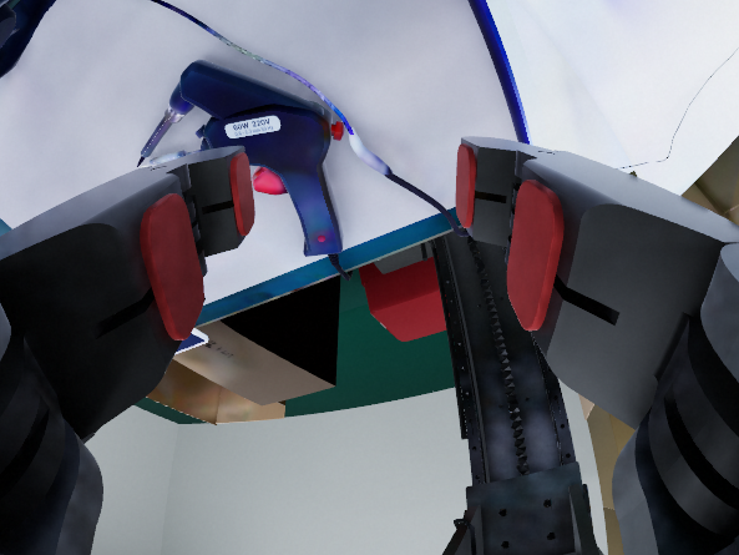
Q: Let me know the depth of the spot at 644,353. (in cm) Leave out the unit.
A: 5.0
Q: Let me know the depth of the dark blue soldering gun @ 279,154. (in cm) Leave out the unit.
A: 21.6
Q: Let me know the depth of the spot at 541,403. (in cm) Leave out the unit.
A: 43.7
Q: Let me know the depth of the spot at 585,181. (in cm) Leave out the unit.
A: 6.3
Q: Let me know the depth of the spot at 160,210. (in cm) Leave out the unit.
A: 6.7
